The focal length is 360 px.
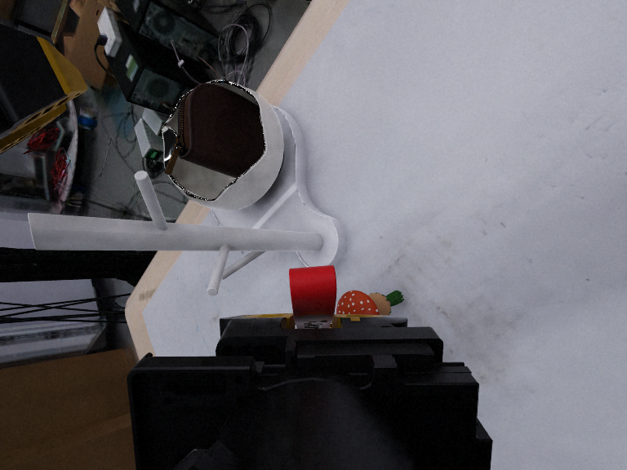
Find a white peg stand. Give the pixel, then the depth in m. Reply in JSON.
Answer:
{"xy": [319, 238], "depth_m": 0.369}

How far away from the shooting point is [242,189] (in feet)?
1.18

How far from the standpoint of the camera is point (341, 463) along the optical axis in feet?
0.23

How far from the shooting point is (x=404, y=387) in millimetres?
99

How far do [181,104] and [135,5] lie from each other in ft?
4.71

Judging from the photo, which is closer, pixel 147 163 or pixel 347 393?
pixel 347 393

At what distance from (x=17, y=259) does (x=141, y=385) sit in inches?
54.92

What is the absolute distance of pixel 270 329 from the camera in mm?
118

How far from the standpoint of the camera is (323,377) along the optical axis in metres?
0.10

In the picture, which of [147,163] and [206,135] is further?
[147,163]

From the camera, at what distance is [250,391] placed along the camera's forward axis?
0.10m

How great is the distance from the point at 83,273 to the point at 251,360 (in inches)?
57.99

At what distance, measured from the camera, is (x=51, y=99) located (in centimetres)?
21.8

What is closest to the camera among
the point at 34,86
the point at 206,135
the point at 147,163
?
the point at 34,86

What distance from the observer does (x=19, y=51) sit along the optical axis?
0.21 m

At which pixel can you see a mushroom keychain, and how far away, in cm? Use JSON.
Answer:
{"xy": [307, 314], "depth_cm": 14.3}

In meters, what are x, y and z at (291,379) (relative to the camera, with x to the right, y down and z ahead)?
(-0.006, 0.040, 0.099)

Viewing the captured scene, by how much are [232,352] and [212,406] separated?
1.7 cm

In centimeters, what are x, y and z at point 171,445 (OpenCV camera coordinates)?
(-4.2, 6.2, 10.6)
